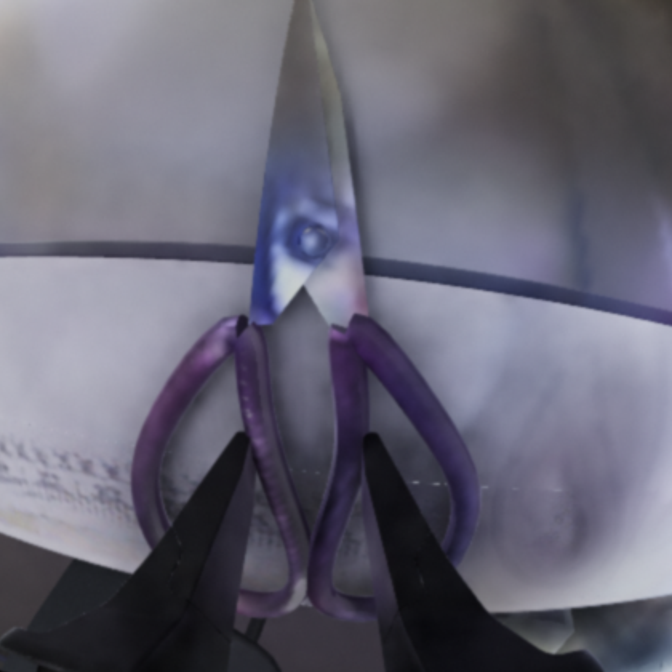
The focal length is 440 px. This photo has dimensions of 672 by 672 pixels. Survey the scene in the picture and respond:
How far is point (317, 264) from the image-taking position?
0.334ft

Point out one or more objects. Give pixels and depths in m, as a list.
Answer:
- purple handled scissors [301,229]: 0.099 m

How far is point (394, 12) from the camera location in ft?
0.30

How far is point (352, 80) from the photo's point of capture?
96 millimetres

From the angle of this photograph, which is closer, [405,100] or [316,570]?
[405,100]

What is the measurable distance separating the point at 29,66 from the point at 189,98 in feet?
0.19

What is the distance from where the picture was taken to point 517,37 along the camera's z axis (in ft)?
0.30

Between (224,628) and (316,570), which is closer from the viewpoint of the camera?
(224,628)

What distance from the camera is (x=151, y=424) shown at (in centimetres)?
10.9

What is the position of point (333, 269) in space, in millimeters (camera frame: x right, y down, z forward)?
(-1, -16, 104)

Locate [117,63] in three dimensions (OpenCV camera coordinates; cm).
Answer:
(-5.8, -7.5, 9.4)

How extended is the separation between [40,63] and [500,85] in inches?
5.01

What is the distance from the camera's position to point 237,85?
96mm

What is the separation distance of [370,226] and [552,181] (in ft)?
0.16

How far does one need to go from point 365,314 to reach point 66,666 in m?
0.10

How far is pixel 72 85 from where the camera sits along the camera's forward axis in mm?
95

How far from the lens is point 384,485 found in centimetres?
9.5
